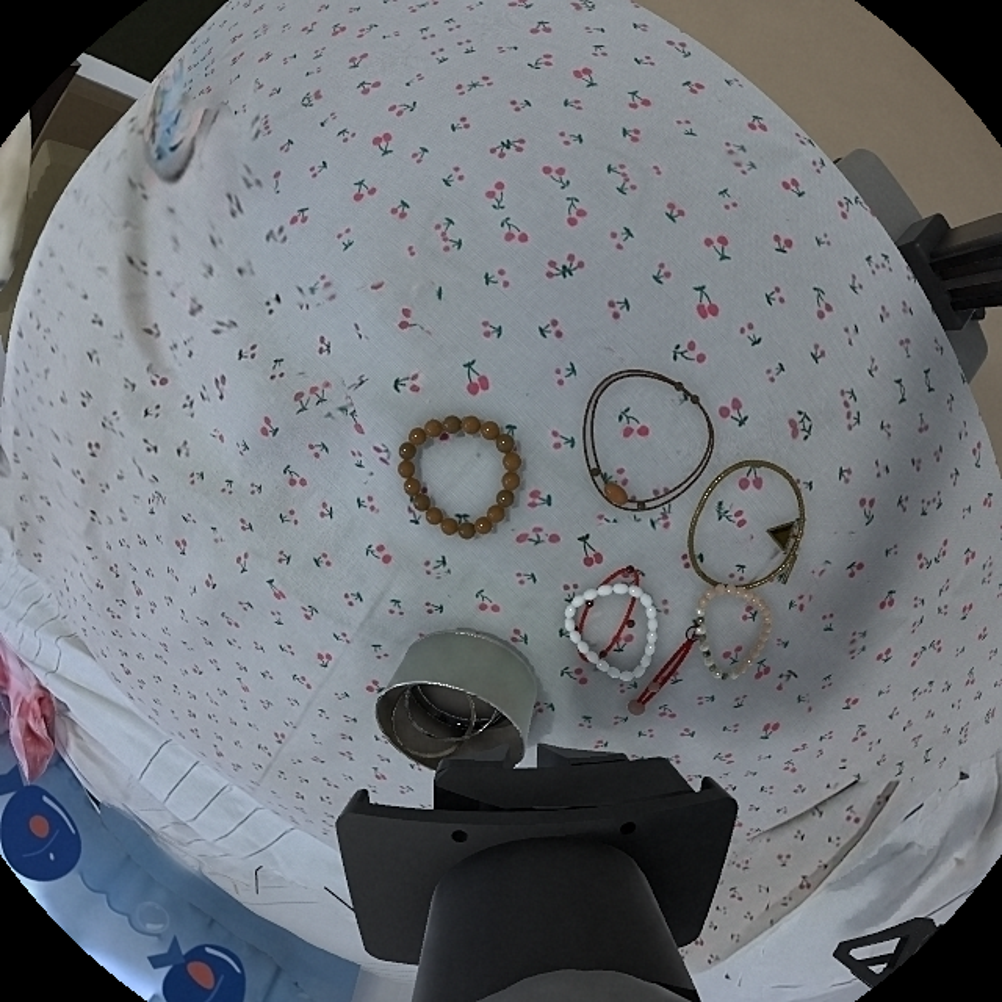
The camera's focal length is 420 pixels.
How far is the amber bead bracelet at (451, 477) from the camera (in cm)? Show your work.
Actual size: about 6.8 cm
Endpoints: (400, 477), (519, 477)
Size in pixels = 519 - 400 = 119 px
Distance = focal length * actual size / size in pixels = 420 * 6.8 / 119 = 24.0 cm
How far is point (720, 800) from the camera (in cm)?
7.7
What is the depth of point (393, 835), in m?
0.077
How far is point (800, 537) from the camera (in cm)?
20.2
